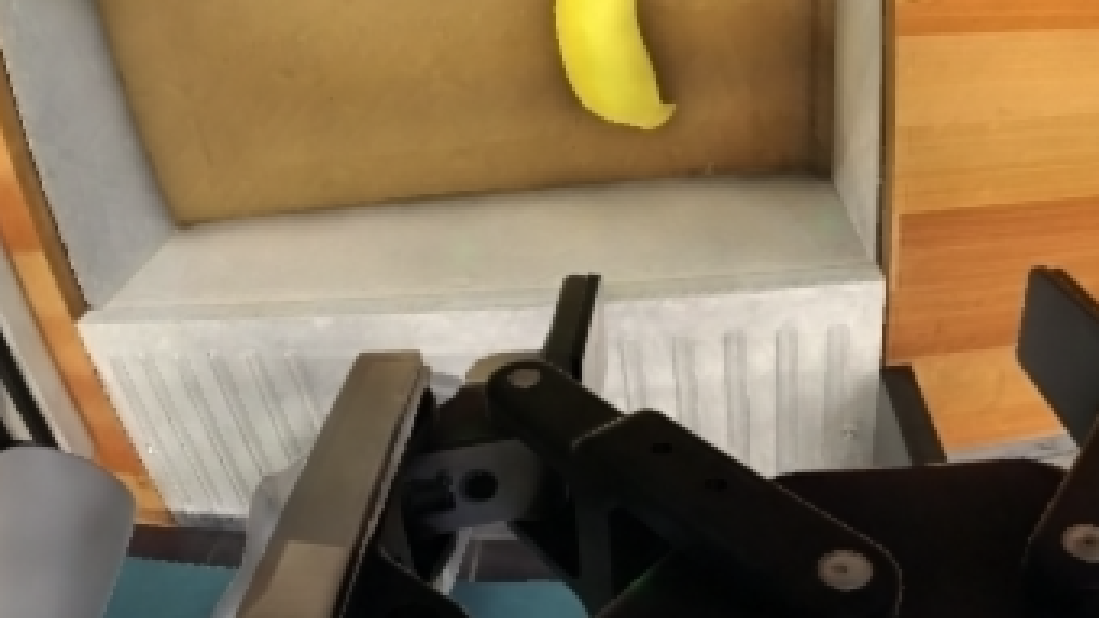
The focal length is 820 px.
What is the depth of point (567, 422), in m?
0.102
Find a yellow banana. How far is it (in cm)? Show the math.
Position in the image: (622, 69)
Edges: (555, 26), (636, 12)
Apparent size = sqrt((636 - 555)**2 + (26 - 12)**2) = 82 px
Real size ~ 3.1 cm
Distance from the camera = focal length * real size / apparent size = 820 * 3.1 / 82 = 31.0 cm
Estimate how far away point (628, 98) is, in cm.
31.8
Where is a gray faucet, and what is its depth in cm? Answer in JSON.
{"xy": [53, 574], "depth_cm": 12.4}
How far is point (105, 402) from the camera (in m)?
0.296
